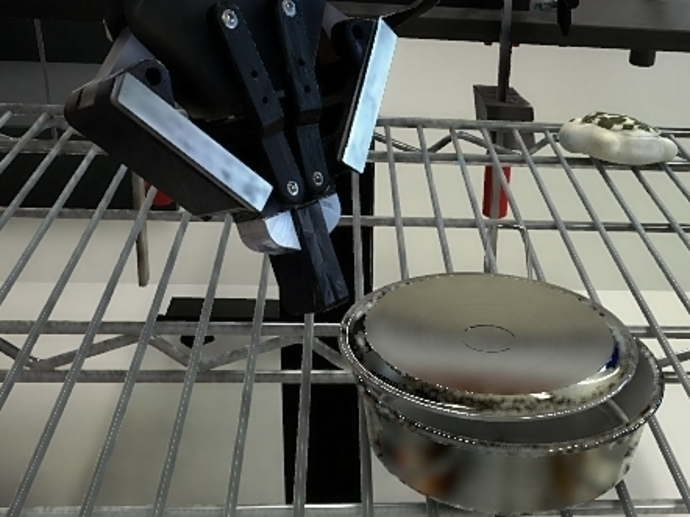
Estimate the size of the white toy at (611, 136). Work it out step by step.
Real span ≈ 7.0 cm
Endpoints: (560, 128), (677, 148)
Apparent span = √((677 - 560)² + (148 - 128)²) = 119 px
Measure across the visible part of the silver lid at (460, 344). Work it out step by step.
Real span ≈ 9.7 cm
Endpoints: (338, 333), (638, 360)
Apparent span = √((638 - 338)² + (360 - 333)²) = 301 px
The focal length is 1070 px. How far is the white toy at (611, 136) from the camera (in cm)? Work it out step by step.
Depth = focal length · real span / apparent span = 1070 · 7.0 / 119 = 62.9 cm
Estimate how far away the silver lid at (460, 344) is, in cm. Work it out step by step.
Depth = focal length · real span / apparent span = 1070 · 9.7 / 301 = 34.5 cm
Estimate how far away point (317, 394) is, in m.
0.999
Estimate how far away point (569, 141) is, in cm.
60.9
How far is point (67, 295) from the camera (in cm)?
195.5
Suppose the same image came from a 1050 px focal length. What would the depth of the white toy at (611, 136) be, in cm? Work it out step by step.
Depth = focal length · real span / apparent span = 1050 · 7.0 / 119 = 61.8 cm
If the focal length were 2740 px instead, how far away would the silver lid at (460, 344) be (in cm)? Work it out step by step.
Depth = focal length · real span / apparent span = 2740 · 9.7 / 301 = 88.3 cm
